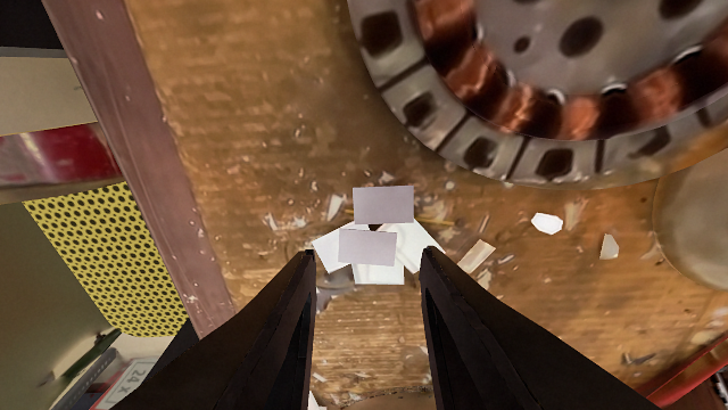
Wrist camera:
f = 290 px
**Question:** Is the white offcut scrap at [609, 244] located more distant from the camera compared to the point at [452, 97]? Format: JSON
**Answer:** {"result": true}

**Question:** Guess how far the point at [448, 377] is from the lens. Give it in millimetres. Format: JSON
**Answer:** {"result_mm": 77}

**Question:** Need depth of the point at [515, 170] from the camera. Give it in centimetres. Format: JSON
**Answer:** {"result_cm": 9.8}

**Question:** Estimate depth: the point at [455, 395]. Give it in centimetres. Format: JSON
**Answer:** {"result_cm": 7.5}

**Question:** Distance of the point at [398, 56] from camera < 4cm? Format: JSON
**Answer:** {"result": false}

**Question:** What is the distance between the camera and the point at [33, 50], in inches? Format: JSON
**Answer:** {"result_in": 10.6}

